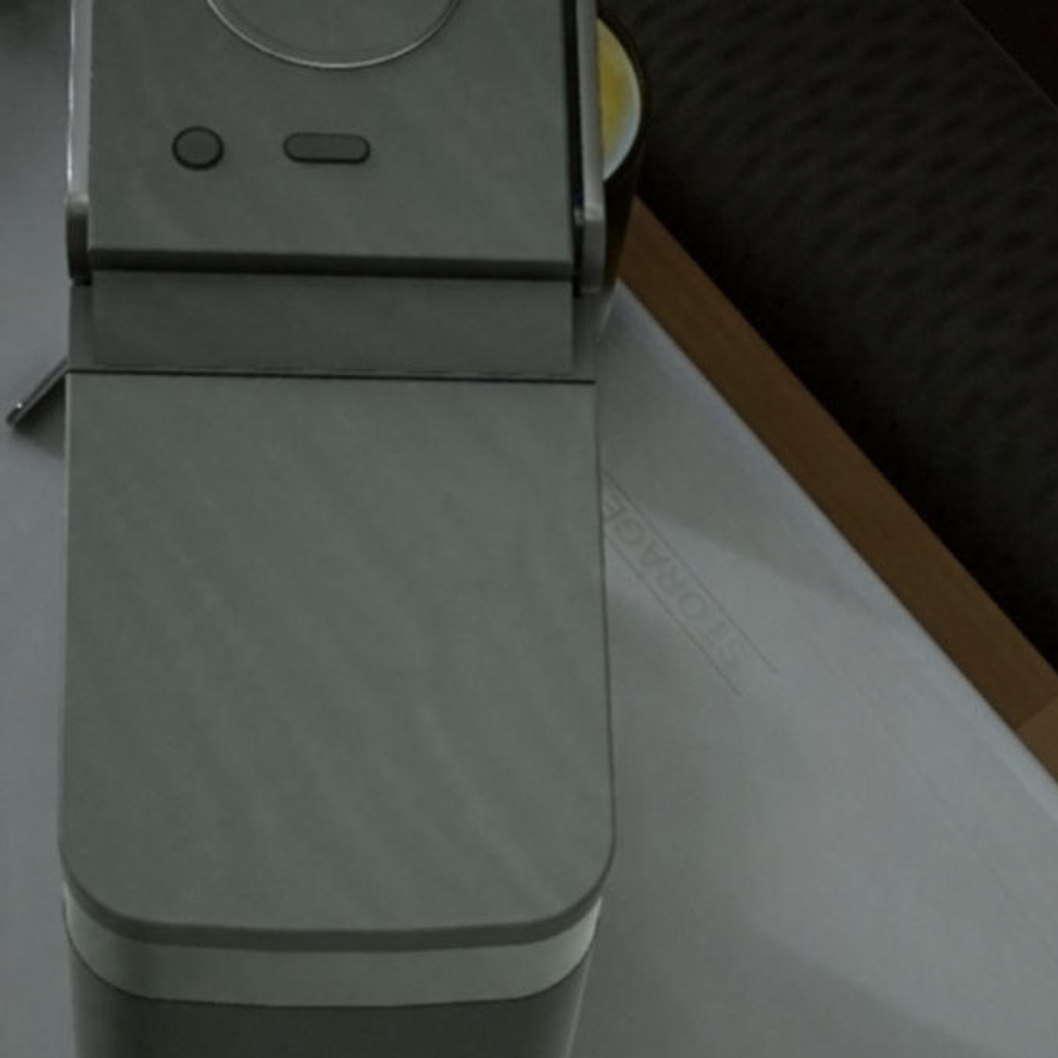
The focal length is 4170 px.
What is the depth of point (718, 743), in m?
1.178
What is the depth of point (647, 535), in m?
1.204
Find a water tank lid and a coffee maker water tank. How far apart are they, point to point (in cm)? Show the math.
Water tank lid: at (319, 754), depth ≈ 83.3 cm
Coffee maker water tank: at (219, 980), depth ≈ 83.8 cm
Offset in the image plane ≈ 5.0 cm
Depth offset = 83.8 − 83.3 = 0.5 cm
Straight-line distance = √(offset in the image plane² + depth offset²) = √(5.0² + 0.5²) = 5.0 cm
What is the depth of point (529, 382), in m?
0.879
